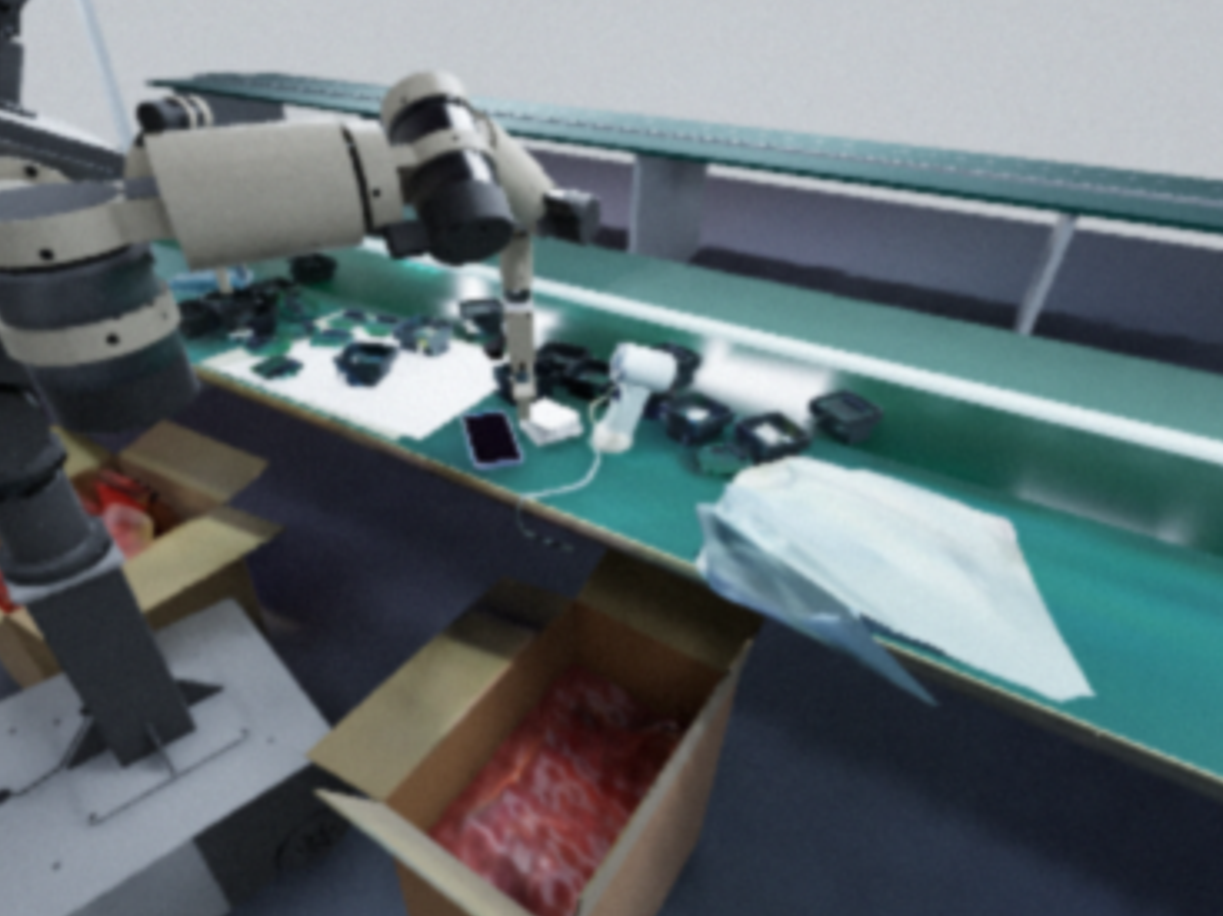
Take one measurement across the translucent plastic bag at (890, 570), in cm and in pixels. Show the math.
True size ≈ 43.4 cm
Edge pixels: (727, 486), (1079, 668)
Size in the image = sqrt((1079 - 727)^2 + (668 - 486)^2) = 396 px
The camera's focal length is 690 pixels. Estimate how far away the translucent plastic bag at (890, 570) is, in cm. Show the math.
Distance = focal length * true size / size in the image = 690 * 43.4 / 396 = 75.6 cm
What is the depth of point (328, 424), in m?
1.196
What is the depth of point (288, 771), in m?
1.175
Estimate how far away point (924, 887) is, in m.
1.343
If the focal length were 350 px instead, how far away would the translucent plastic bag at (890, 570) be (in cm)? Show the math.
Distance = focal length * true size / size in the image = 350 * 43.4 / 396 = 38.4 cm
